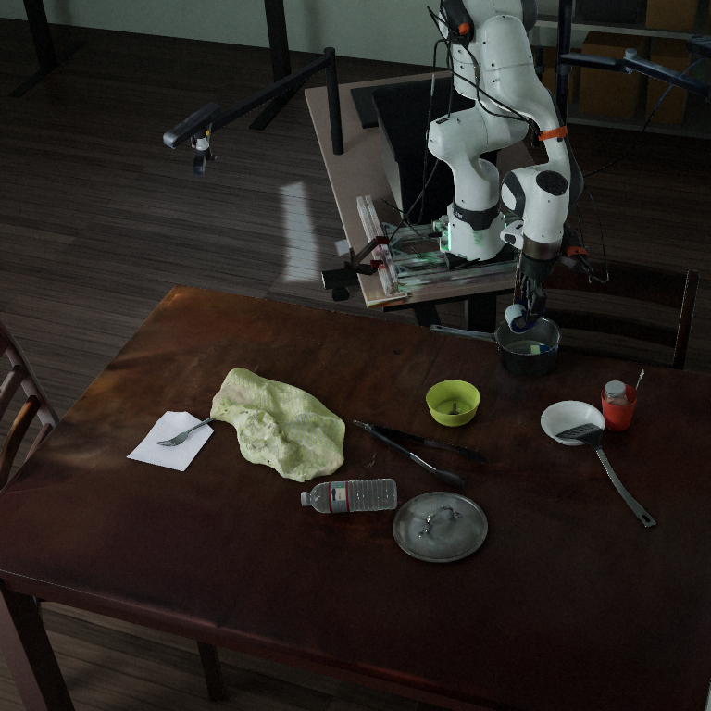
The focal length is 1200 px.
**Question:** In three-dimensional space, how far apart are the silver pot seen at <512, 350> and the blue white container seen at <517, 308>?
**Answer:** 17 cm

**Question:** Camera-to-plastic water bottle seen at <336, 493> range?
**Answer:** 245 cm

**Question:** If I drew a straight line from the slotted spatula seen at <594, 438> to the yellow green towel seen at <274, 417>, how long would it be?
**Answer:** 72 cm

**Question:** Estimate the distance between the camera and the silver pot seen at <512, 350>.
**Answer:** 286 cm

